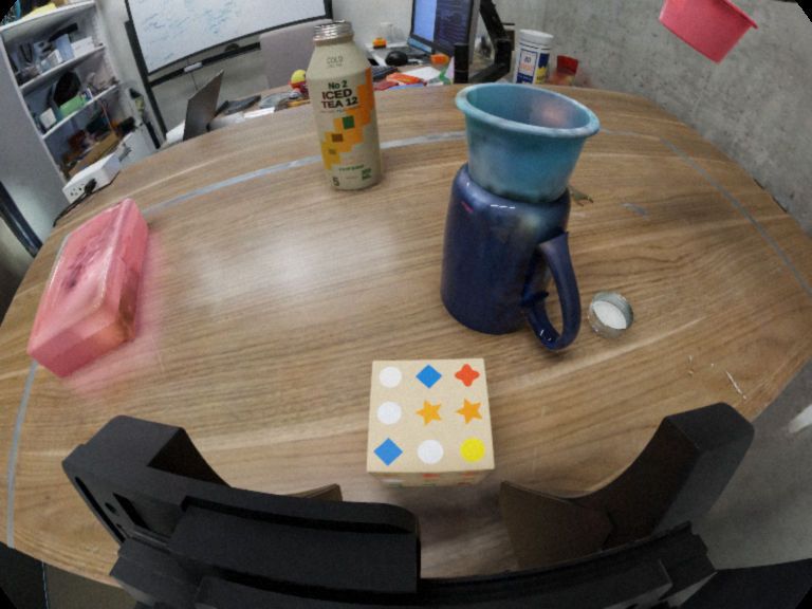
What is the depth gap between the gripper fingertips and the bottle at (330, 88), along the approach direction only (millimeters)? Digits only.
=> 206
How far apart sideways are the gripper tips and the bottle cap, and in what direction (millimeters)? Digits only. Positive means right.
=> +165
Determine the left-right offset of the pink box at (74, 314) from the fingertips. Give it in millimeters. Digits only. Count right as positive.
=> -304
Advance the TCP 60mm along its approach direction: would it remain short of the pink box at (74, 314)? (yes/no)
=> yes
How far do I need to slide sideways to line up with the blue stacking cup at (548, 143) (millimeters)? Digits only. Count right as positive.
=> +56
Please state the horizontal and vertical adjustment that aligns the gripper's axis with the spot at (106, 274). Give it in millimeters. Digits only. Positive means right and up.
=> [-287, +79]
From the tips of the fingers, how far forward along the approach axis is the pink stacking cup at (678, 30) (millimeters)? Digits only.
=> 63
to point at the pink stacking cup at (678, 30) how must the gripper move in left right and up down
Give it in millimeters. Digits only. Count right and up as positive.
=> [+166, +256]
